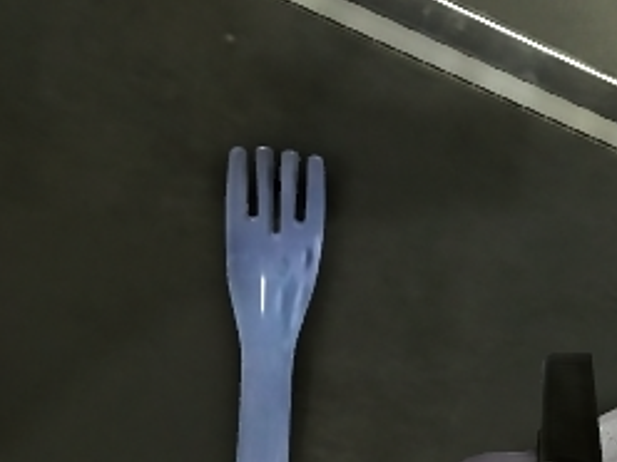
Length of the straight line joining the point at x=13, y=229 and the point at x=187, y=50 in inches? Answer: About 2.8 inches
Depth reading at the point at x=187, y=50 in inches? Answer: About 12.2 inches
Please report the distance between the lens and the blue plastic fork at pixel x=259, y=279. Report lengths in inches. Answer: About 12.9 inches
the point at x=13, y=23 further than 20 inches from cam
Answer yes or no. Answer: No
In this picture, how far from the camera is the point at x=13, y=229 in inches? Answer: About 13.1 inches
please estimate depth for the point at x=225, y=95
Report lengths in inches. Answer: About 12.3 inches
